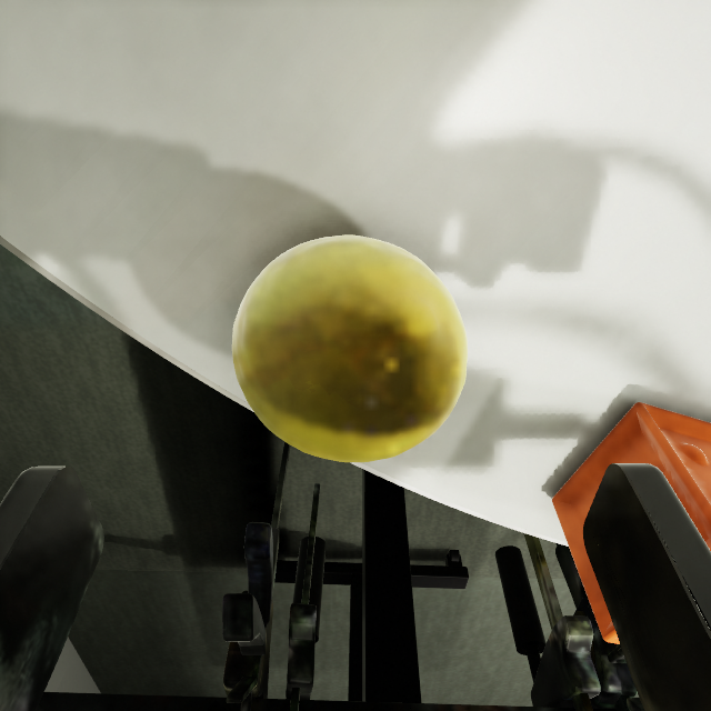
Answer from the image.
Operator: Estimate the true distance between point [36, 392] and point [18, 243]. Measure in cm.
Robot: 116.1 centimetres.
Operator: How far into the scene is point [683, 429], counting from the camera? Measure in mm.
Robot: 171 millimetres.
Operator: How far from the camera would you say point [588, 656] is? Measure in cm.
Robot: 33.9 centimetres.
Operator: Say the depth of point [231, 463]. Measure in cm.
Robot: 125.6 centimetres.
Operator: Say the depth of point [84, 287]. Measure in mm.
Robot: 147 millimetres.
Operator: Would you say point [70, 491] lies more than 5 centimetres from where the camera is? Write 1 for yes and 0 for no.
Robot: 1
